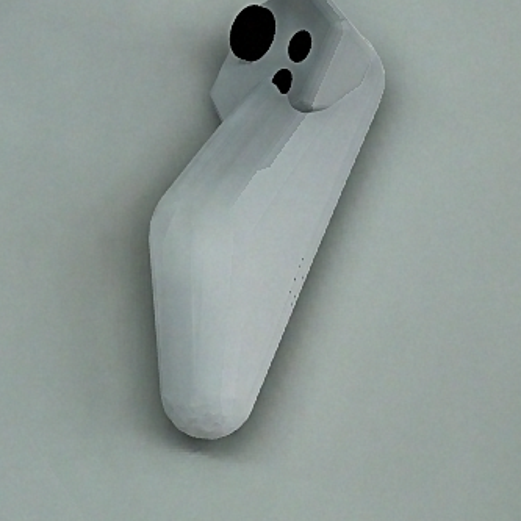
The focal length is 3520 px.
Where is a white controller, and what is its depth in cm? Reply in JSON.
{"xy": [215, 319], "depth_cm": 101.9}
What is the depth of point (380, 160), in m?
1.069
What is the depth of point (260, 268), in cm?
102.7
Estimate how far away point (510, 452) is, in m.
1.035
